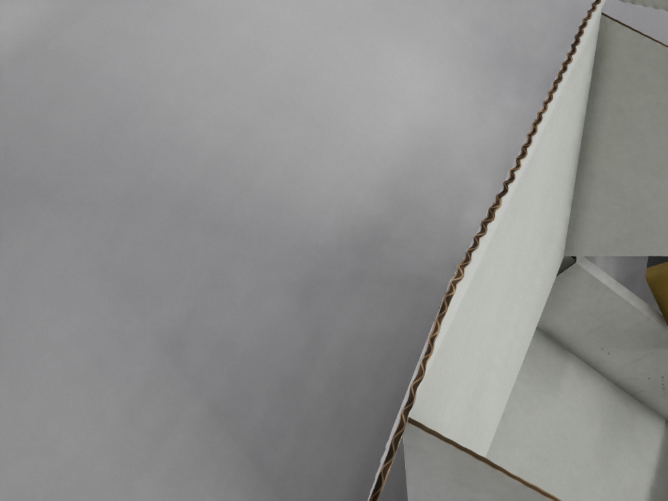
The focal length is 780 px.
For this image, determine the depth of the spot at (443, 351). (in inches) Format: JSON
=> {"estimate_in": 5.6}
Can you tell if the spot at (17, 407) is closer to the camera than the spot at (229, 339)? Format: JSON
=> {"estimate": true}
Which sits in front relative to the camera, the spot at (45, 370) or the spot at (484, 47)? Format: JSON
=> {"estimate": "spot at (45, 370)"}
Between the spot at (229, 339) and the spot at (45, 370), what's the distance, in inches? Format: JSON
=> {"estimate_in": 2.3}
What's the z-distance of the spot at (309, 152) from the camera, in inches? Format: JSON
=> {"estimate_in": 12.2}
